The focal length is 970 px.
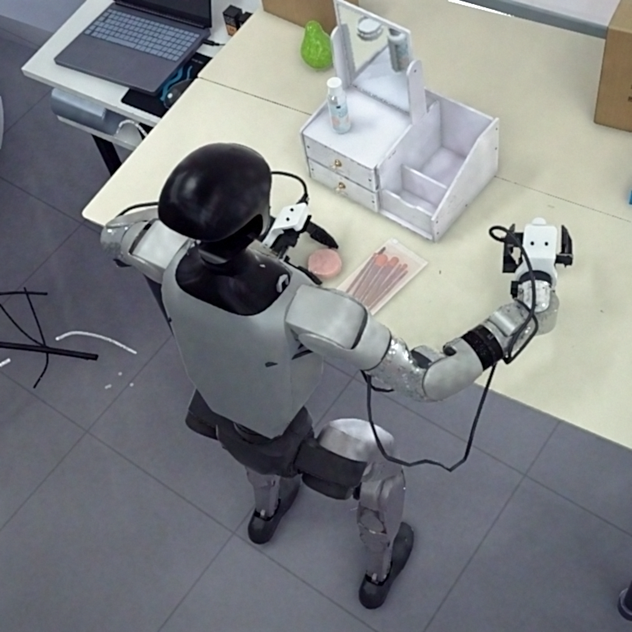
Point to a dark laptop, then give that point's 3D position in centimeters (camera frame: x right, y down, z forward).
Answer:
(144,61), at (-39.0, -57.8, 220.4)

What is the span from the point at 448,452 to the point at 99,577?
33.69 inches

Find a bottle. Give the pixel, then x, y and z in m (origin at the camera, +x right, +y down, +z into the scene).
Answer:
[337,117], at (0.036, -0.330, 1.610)

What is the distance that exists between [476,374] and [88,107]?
1351 millimetres

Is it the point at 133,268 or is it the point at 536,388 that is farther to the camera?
the point at 133,268

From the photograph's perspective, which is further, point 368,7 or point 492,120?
point 368,7

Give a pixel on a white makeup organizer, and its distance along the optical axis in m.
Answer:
(427, 154), 1.714 m

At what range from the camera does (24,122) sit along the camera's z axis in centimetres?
308.1

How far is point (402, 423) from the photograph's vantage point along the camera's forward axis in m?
2.332

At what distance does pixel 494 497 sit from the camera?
220.2cm

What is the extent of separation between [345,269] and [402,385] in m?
0.368

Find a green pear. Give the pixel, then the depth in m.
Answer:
(322, 58), 1.876 m

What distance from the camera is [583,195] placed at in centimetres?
165.2

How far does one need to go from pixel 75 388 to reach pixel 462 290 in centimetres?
129.0

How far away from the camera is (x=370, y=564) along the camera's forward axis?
6.735 ft

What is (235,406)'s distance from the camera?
1420 millimetres

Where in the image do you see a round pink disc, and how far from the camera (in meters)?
(324, 265), 1.625 meters

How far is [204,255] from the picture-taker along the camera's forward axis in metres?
1.217

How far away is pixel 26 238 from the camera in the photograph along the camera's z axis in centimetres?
281.5

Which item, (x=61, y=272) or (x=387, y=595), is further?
(x=61, y=272)

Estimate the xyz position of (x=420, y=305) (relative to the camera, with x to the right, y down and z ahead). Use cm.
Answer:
(17.0, -1.7, 157.6)

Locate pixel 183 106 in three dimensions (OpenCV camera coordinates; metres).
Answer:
(-0.259, -0.410, 1.900)
